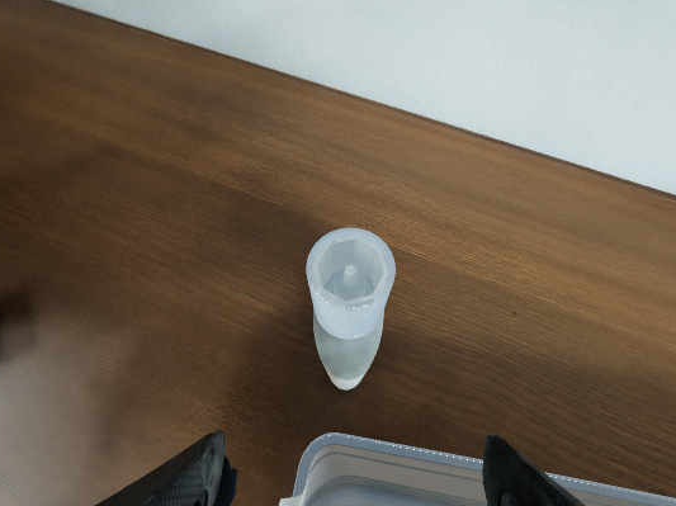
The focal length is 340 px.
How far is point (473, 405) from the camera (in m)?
0.226
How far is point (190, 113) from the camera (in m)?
0.329
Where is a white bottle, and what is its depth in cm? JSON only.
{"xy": [341, 358], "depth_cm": 14.5}
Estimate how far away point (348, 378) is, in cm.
14.4
